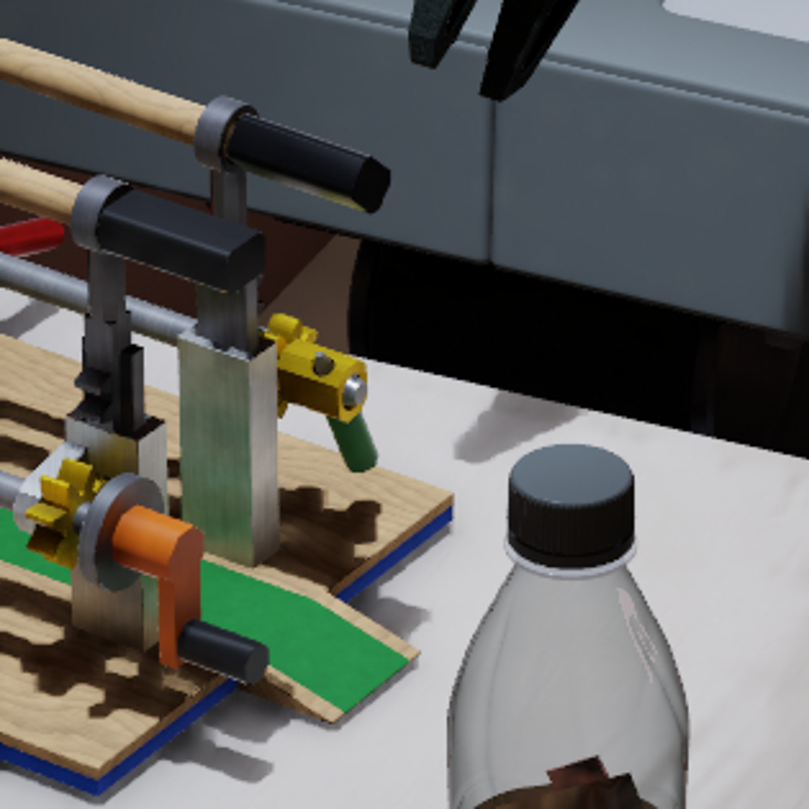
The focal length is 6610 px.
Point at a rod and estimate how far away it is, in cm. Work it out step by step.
Pixel: (252, 150)
Endpoints: (226, 135), (387, 190)
Size in pixels = √((387 − 226)² + (190 − 135)²) = 170 px
Actual size ≈ 4.9 cm
Depth = focal length × actual size ÷ size in pixels = 6610 × 4.9 ÷ 170 = 190.5 cm
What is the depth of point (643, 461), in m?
2.057
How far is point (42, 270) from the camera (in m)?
2.007
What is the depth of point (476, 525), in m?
2.021
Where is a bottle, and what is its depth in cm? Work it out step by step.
Pixel: (568, 758)
Endpoints: (447, 780), (688, 780)
Size in pixels = 688 − 447 = 241 px
Actual size ≈ 6.0 cm
Depth = focal length × actual size ÷ size in pixels = 6610 × 6.0 ÷ 241 = 164.6 cm
